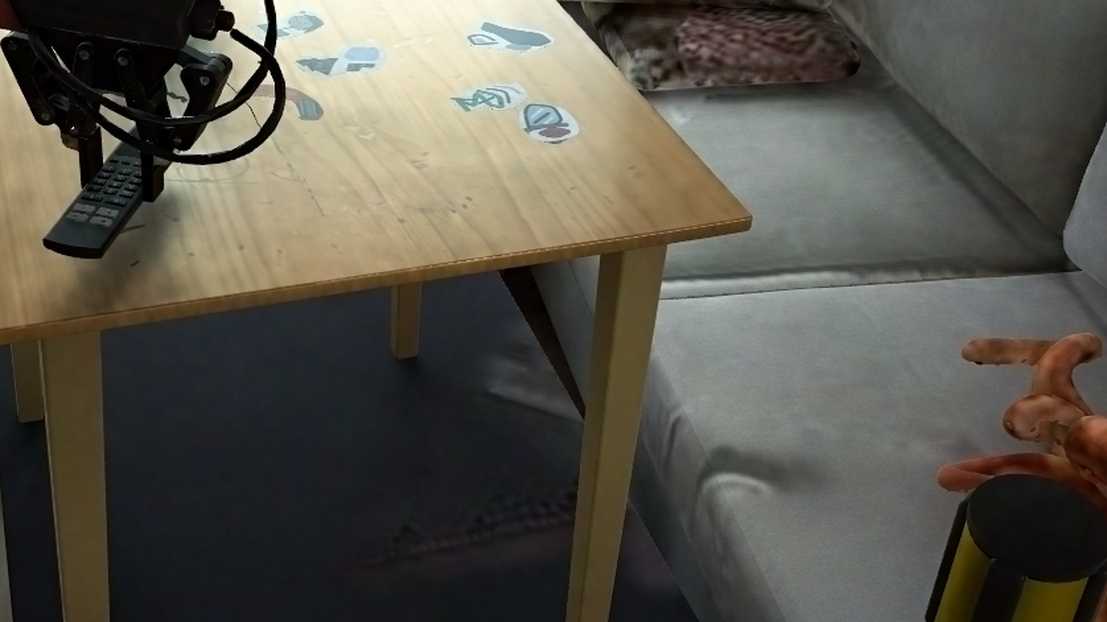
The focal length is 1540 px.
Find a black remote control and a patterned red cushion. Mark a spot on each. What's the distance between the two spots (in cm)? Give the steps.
Black remote control: pixel (95, 209), depth ≈ 93.0 cm
Patterned red cushion: pixel (786, 44), depth ≈ 229.0 cm
Gap across the image ≈ 74.9 cm
Depth gap = 229.0 − 93.0 = 136.0 cm
Straight-line distance = √(gap across the image² + depth gap²) = √(74.9² + 136.0²) = 155.3 cm
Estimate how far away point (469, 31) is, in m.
1.237
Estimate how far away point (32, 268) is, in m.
0.925
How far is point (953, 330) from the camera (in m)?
1.824
